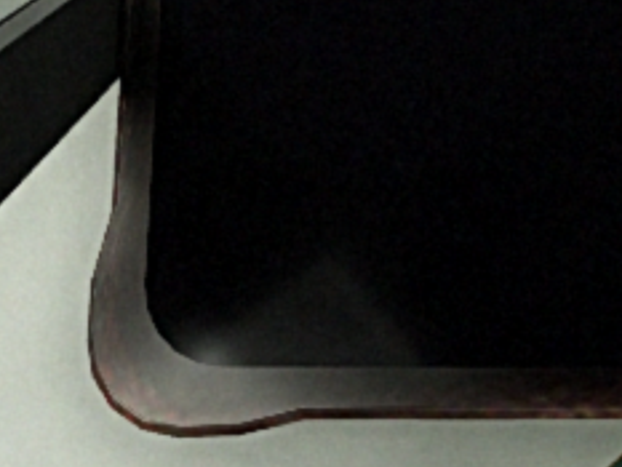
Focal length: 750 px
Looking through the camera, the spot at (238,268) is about 8.6 centimeters away.
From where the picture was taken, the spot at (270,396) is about 8.6 centimeters away.
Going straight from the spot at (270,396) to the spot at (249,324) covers 0.8 centimeters.
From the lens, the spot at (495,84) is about 8.0 centimeters away.
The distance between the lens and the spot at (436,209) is 8.2 centimeters.
